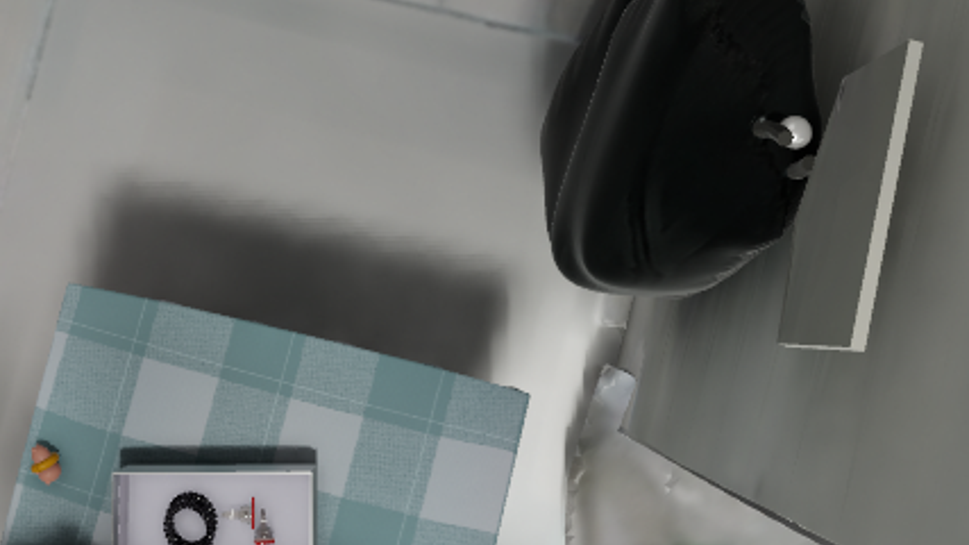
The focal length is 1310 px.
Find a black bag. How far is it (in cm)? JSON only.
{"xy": [625, 130], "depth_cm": 103.9}
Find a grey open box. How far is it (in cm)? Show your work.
Location: (155, 487)
Opposite edges: (111, 523), (317, 523)
Apparent span = 317 − 111 = 206 px
Physical span ≈ 19.3 cm
Distance = focal length × physical span ÷ apparent span = 1310 × 19.3 ÷ 206 = 122.7 cm
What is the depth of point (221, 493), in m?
1.270
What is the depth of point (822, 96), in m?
1.047
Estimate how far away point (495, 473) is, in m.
1.265
